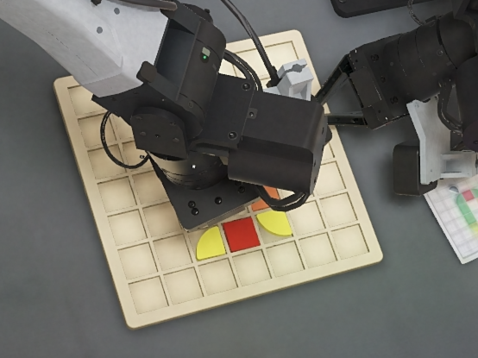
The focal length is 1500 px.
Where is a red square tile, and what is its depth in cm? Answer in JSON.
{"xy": [248, 237], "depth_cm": 123.8}
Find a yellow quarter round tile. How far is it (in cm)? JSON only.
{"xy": [207, 248], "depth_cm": 122.5}
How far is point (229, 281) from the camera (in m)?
1.223
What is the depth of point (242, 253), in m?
1.233
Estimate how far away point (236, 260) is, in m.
1.233
